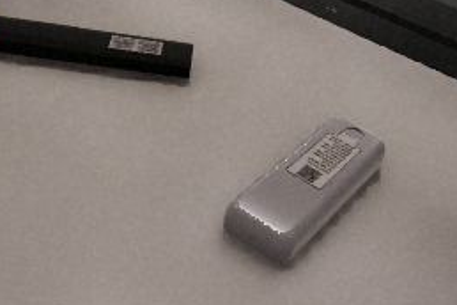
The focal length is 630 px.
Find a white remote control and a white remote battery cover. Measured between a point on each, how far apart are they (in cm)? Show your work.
White remote control: at (294, 208), depth ~ 36.0 cm
White remote battery cover: at (314, 169), depth ~ 38.7 cm
Offset across the image ~ 2.8 cm
Depth offset = 38.7 - 36.0 = 2.7 cm
Distance = sqrt(offset across the image**2 + depth offset**2) = sqrt(2.8**2 + 2.7**2) = 3.9 cm
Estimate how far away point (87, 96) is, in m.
0.447
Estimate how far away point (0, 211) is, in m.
0.355
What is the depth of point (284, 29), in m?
0.561
